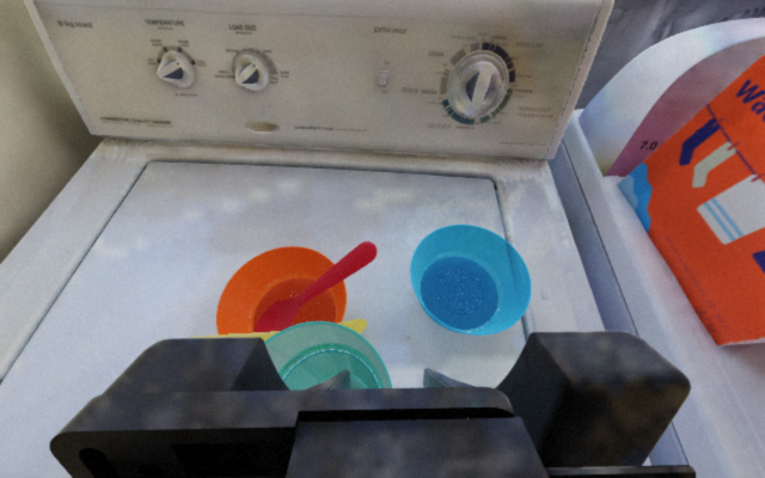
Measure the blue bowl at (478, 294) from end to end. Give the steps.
Physical span ≈ 12.0 cm
Endpoints: (411, 280), (530, 280)
Apparent span = 530 − 411 = 119 px
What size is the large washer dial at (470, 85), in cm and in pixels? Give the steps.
Physical span ≈ 6.5 cm
Endpoints: (450, 85), (504, 85)
Apparent span = 504 − 450 = 54 px
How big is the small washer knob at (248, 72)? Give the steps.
Physical span ≈ 3.8 cm
Endpoints: (235, 72), (267, 72)
Apparent span = 267 − 235 = 32 px
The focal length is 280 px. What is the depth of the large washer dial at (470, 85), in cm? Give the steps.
Depth = focal length × physical span / apparent span = 280 × 6.5 / 54 = 33.7 cm
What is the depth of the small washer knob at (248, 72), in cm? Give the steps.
Depth = focal length × physical span / apparent span = 280 × 3.8 / 32 = 33.2 cm
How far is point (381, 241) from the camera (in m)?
0.356
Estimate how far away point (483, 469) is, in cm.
3.2
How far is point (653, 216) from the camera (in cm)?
35.7
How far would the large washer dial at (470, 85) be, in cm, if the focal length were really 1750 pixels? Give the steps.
Depth = focal length × physical span / apparent span = 1750 × 6.5 / 54 = 210.6 cm
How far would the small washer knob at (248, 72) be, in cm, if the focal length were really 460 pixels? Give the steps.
Depth = focal length × physical span / apparent span = 460 × 3.8 / 32 = 54.6 cm
